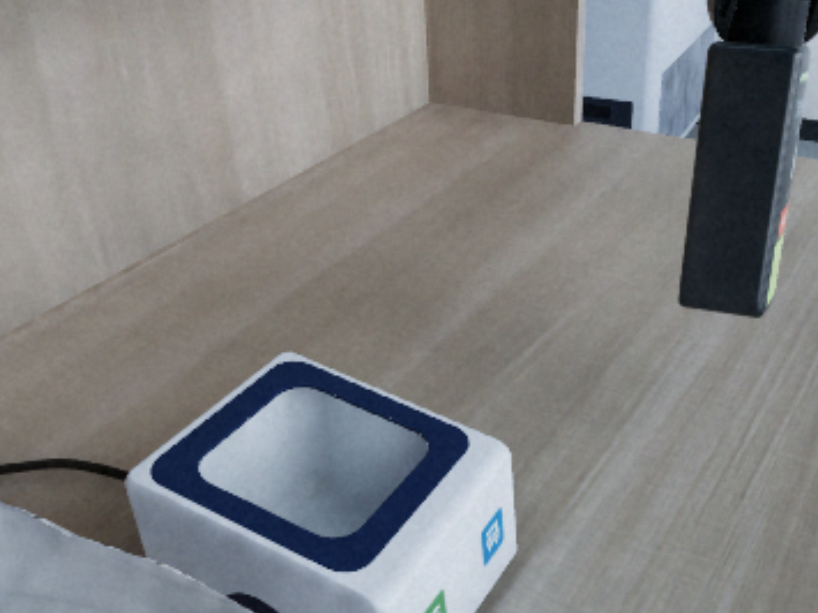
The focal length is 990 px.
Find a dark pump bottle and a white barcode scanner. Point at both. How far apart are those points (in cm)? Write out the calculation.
Dark pump bottle: at (731, 109), depth ≈ 36.1 cm
White barcode scanner: at (344, 570), depth ≈ 32.3 cm
Difference across the image ≈ 20.9 cm
Depth difference = 36.1 − 32.3 = 3.8 cm
Straight-line distance = √(difference across the image² + depth difference²) = √(20.9² + 3.8²) = 21.2 cm
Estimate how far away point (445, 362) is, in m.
0.537
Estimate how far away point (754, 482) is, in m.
0.452
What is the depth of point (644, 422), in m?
0.491
